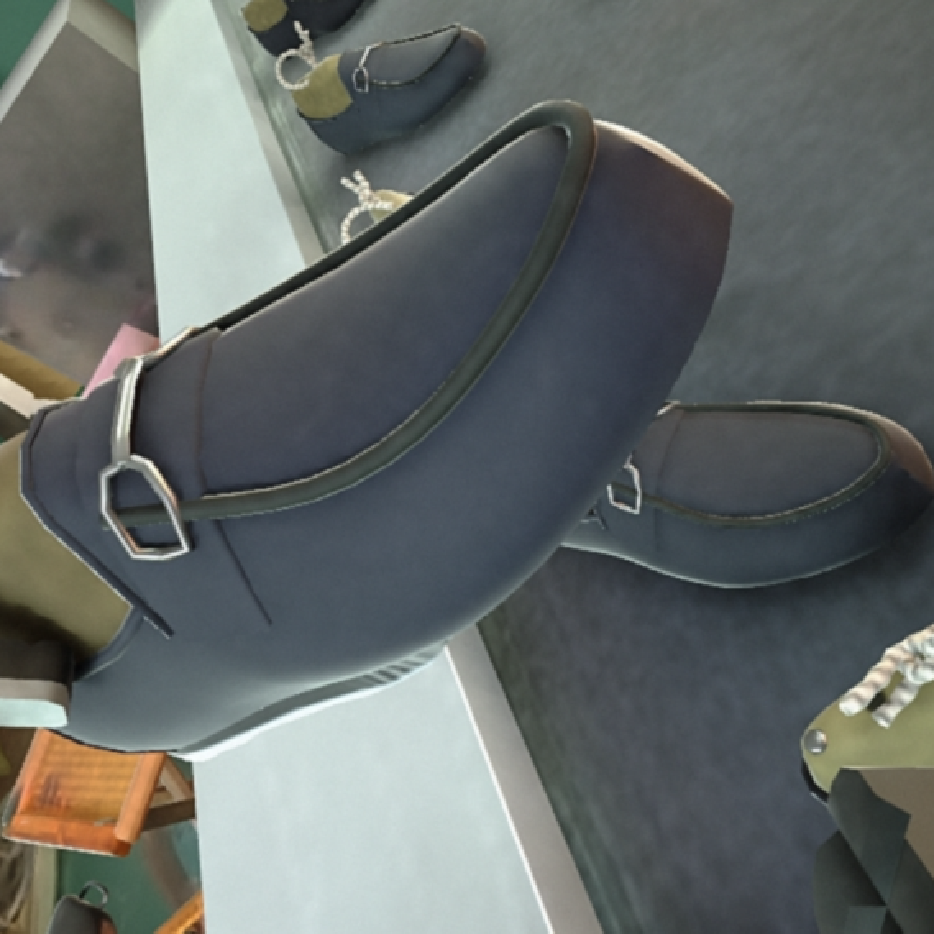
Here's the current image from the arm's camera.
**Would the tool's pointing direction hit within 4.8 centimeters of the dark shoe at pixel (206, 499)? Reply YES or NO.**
YES

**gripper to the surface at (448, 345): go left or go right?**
right

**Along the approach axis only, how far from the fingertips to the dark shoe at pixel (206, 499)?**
11.4 centimeters

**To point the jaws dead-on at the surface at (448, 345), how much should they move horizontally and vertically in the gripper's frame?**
right 1.7 centimeters / up 1.2 centimeters

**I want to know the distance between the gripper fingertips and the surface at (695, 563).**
41.5 centimeters

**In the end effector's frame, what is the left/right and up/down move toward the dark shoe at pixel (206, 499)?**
left 2.6 centimeters / down 2.2 centimeters

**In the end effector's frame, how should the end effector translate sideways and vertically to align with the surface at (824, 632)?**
right 19.7 centimeters / down 17.1 centimeters

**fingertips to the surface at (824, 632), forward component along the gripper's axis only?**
31.1 centimeters

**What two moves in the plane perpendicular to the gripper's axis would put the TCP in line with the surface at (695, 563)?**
right 15.5 centimeters / down 16.0 centimeters

